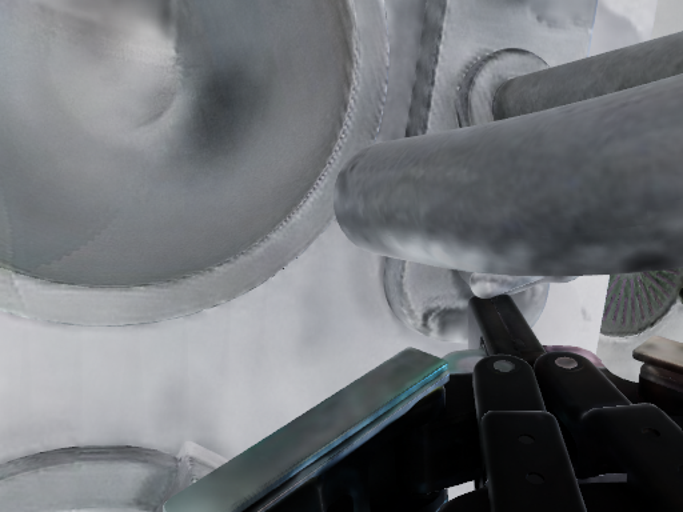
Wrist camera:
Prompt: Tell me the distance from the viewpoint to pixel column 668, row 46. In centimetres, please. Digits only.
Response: 13

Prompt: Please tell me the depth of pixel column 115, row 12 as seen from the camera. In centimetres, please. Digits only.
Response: 22

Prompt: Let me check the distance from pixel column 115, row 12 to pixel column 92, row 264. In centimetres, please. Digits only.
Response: 10

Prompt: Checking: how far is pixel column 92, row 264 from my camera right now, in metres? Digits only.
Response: 0.18

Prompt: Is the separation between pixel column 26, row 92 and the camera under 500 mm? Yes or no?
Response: Yes

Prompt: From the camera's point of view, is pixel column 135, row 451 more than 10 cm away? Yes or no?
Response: Yes

